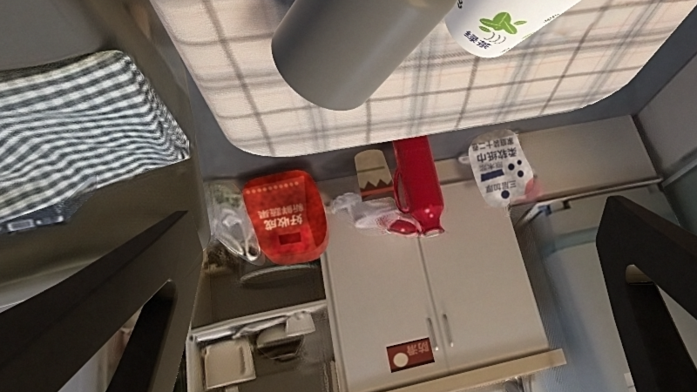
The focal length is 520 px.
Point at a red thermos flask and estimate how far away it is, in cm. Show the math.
Location: (419, 179)
Endpoints: (393, 193), (438, 182)
Apparent span = sqrt((438 - 393)^2 + (193 - 182)^2) = 46 px
True span ≈ 15.0 cm
Depth = focal length * true span / apparent span = 520 * 15.0 / 46 = 169.6 cm
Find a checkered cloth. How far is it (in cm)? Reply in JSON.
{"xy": [83, 137], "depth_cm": 75.7}
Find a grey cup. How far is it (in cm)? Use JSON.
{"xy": [363, 15], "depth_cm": 25.9}
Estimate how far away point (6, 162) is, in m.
0.729
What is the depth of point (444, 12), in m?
0.267
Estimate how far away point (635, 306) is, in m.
0.100
